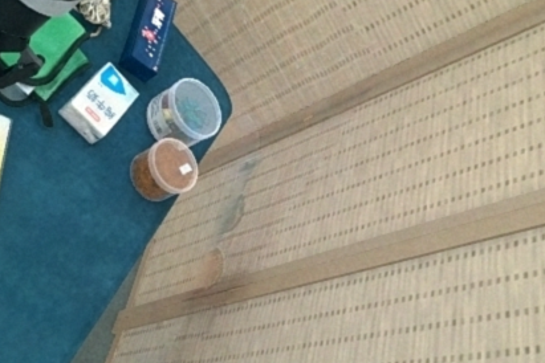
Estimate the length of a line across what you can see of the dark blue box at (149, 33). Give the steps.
Real span ≈ 6.2 cm
Endpoints: (130, 27), (167, 39)
Span in the image = √((167 − 130)² + (39 − 27)²) = 39 px
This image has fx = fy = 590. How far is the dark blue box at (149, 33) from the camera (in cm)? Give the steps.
Depth = focal length × real span / span in the image = 590 × 6.2 / 39 = 93.8 cm
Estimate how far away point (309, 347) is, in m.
1.13
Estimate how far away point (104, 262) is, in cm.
84.7
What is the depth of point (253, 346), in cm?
124.7
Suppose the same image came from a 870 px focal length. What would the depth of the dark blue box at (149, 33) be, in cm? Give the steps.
Depth = focal length × real span / span in the image = 870 × 6.2 / 39 = 138.3 cm
